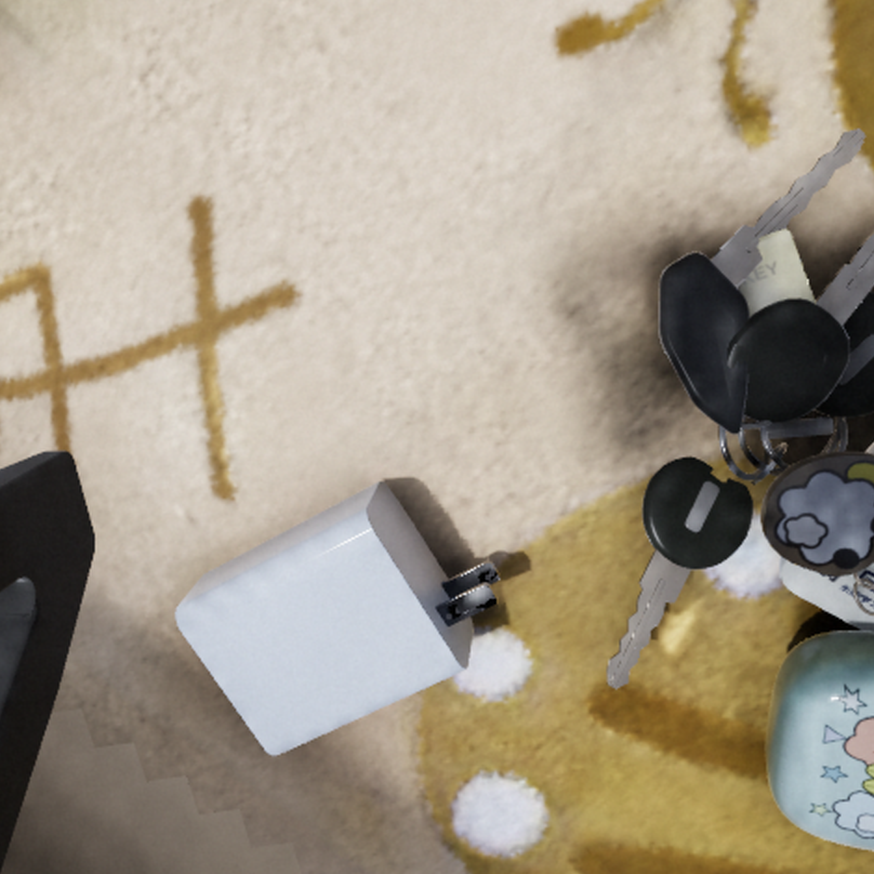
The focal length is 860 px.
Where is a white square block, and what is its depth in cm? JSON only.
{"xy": [339, 651], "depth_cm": 22.4}
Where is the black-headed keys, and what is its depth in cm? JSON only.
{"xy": [798, 359], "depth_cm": 20.3}
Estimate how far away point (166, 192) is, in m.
0.24
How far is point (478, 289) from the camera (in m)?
0.22
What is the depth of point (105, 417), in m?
0.25
